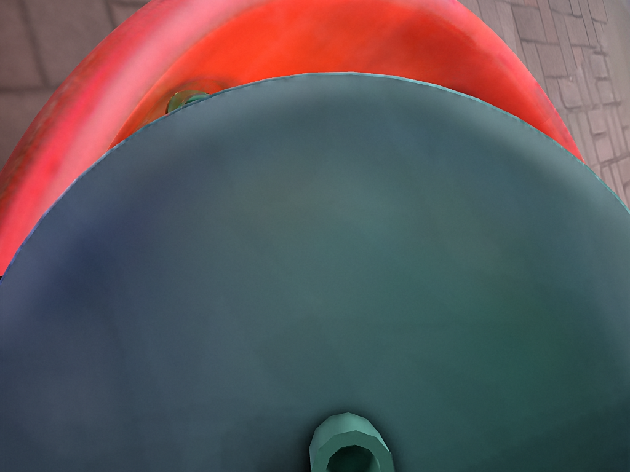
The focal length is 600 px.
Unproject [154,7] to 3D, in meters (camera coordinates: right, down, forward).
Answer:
(-0.064, -0.091, 0.238)

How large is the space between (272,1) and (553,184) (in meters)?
0.27

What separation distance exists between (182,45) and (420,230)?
209mm

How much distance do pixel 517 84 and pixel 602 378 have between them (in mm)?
455

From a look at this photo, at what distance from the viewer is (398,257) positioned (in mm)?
60

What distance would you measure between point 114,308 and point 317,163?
0.03 metres

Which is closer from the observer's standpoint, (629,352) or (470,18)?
(629,352)

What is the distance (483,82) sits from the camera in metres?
0.47

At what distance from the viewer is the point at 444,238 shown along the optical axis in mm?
61

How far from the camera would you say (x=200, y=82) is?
333mm

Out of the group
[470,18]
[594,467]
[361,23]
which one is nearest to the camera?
[594,467]

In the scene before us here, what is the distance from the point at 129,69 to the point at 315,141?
17.8 cm

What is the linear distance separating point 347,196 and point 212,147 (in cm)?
1.5

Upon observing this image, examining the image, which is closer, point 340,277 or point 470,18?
point 340,277

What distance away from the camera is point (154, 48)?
22.9cm

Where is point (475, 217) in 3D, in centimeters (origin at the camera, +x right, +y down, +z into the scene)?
(1.7, -0.2, 6.1)

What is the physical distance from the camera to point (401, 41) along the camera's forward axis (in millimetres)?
422

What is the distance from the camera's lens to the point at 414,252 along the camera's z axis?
0.06 meters

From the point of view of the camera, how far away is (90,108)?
205 mm

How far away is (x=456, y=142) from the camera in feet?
0.21

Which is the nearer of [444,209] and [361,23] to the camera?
[444,209]

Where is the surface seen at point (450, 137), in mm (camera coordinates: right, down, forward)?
(14, -10, 63)

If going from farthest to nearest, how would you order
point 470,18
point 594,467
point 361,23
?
1. point 470,18
2. point 361,23
3. point 594,467
